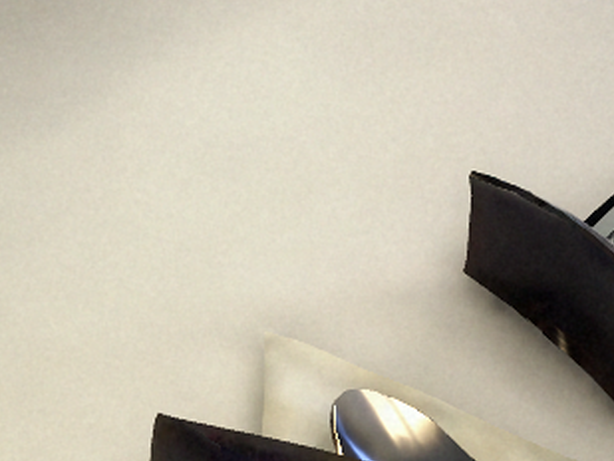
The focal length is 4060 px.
Prompt: Give me the direct distance from the spot at pixel (434, 78) to the spot at pixel (6, 18). Report lengths in inches. Tell me briefly.
Response: Somewhere around 5 inches.

Prompt: How far into the scene is the spot at pixel (217, 380), counting from the camera? Report lengths in inches. Tell me briefly.
Response: The depth is 42 inches.

Prompt: Checking: how far is the spot at pixel (330, 128) from the spot at pixel (388, 235)? Report lengths in inches. Tell me briefly.
Response: approx 2 inches

Prompt: Compute the depth of the spot at pixel (6, 18) in camera coordinates. Report lengths in inches. Tell me briefly.
Response: It's about 47 inches away.

Prompt: Quick one: depth of the spot at pixel (388, 235)? Report lengths in inches. Tell me briefly.
Response: The camera is 44 inches from the spot at pixel (388, 235).

Prompt: Compute the depth of the spot at pixel (330, 128) in camera coordinates. Report lengths in inches. Tell me briefly.
Response: Maybe 46 inches.

